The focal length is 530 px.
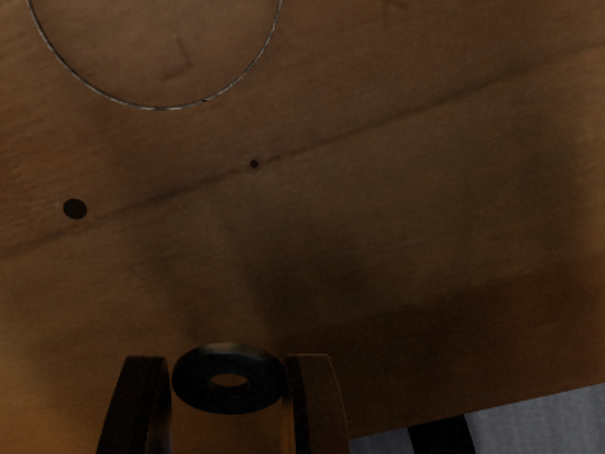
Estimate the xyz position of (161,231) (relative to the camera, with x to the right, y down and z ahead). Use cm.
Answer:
(-5.3, 0.2, 19.4)

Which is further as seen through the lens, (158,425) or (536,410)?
(536,410)

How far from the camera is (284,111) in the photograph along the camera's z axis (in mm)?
177

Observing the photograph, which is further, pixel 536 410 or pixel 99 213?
pixel 536 410

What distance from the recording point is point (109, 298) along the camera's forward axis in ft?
0.68

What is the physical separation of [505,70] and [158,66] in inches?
4.32

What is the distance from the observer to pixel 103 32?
0.524 ft

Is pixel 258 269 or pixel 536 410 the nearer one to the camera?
pixel 258 269

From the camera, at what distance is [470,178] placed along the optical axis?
193 mm

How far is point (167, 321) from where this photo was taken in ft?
0.70

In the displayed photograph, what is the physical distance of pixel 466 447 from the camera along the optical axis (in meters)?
0.35

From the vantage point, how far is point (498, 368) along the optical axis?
23.6 cm

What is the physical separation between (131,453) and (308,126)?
133mm

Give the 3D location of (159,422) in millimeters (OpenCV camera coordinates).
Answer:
(-20, 28, 74)

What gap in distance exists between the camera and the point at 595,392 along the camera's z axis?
1.46 metres

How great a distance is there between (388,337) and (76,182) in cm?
13.8

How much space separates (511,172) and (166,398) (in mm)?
153
